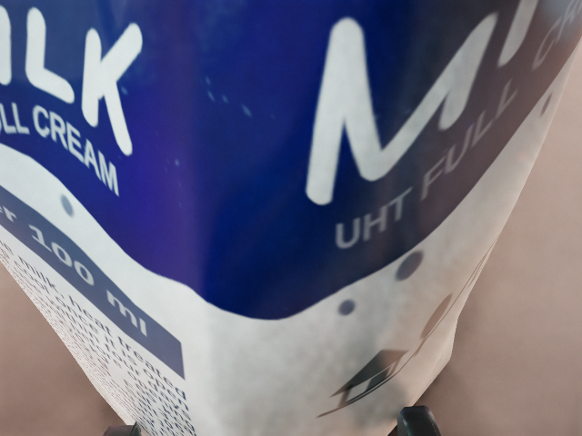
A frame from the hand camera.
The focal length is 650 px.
How far off is the point at column 272, row 377 from whoever took this picture (centimeters)? Number only.
8.8
how far away is the point at column 120, row 143 from the point at column 28, row 266
Measure in centimeters. Number only.
4.3
Say the depth of the point at column 503, row 434. Measure in centimeters. Number only.
17.1
Is it more than 5 centimetres from the camera to the point at column 409, row 329?
Yes.
